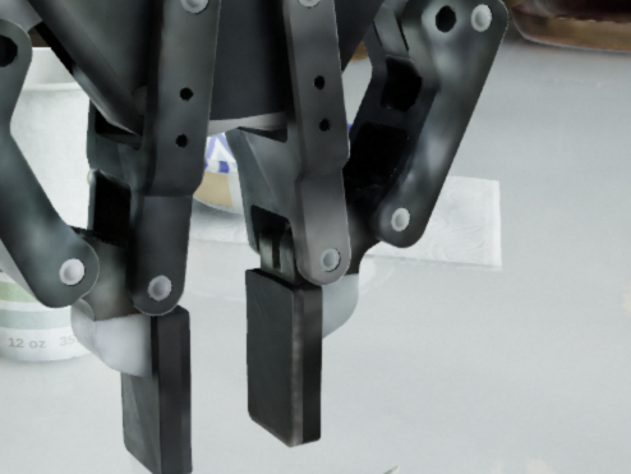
nearer to lens (the spot at pixel [607, 207] / the spot at pixel [166, 267]):
The spot at pixel [166, 267]
camera-to-spot at pixel [124, 125] distance:
22.1 cm
line length the spot at pixel [323, 147] to the spot at pixel [607, 207]:
51.1 cm
depth of the spot at pixel [323, 147]:
23.1 cm
camera-to-spot at pixel [433, 23] distance:
24.4 cm
nearest pick (the spot at pixel [581, 277], the spot at pixel [571, 192]):
The spot at pixel [581, 277]
